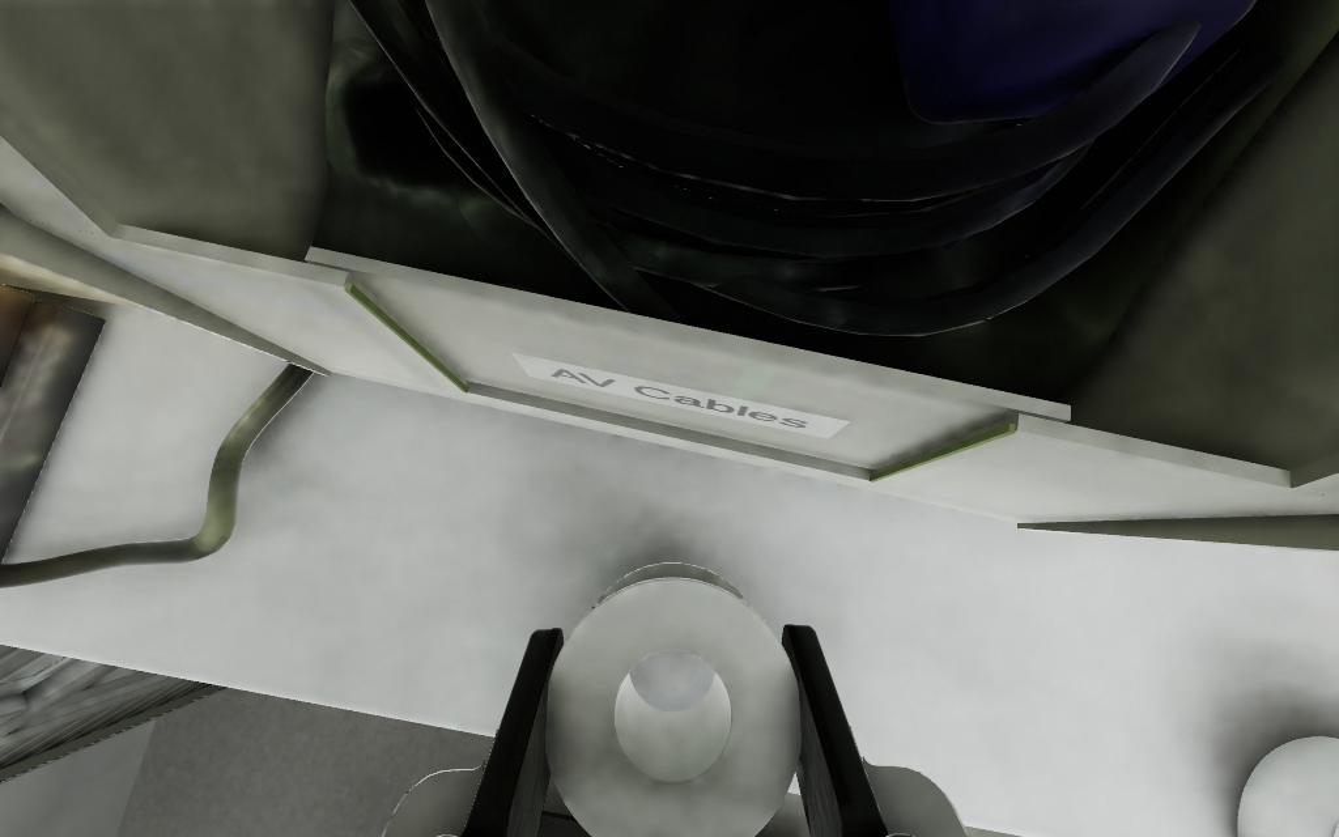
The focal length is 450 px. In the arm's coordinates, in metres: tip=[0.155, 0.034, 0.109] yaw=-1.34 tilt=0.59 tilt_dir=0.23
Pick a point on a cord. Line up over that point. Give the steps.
Cord: at (178, 551)
Where the gripper would land: (671, 611)
Error right in the picture ~ -0.131 m
Error up in the picture ~ 0.021 m
Picture right, in the arm's axes = (cos(yaw), sin(yaw)) = (cos(-1.34), sin(-1.34)) = (0.229, -0.973)
Picture up, in the arm's axes = (-sin(yaw), cos(yaw)) = (0.973, 0.229)
Move = error right * picture right + error up * picture up = -0.131 * (0.229, -0.973) + 0.021 * (0.973, 0.229) = (-0.010, 0.132) m
Goal = tip + move = (0.155, 0.034) + (-0.010, 0.132) = (0.145, 0.166) m
Distance to move = sqrt((-0.010)**2 + 0.132**2) = 0.132 m
Already lined up (within 0.02 m)? 0.132 >= 0.02, so no
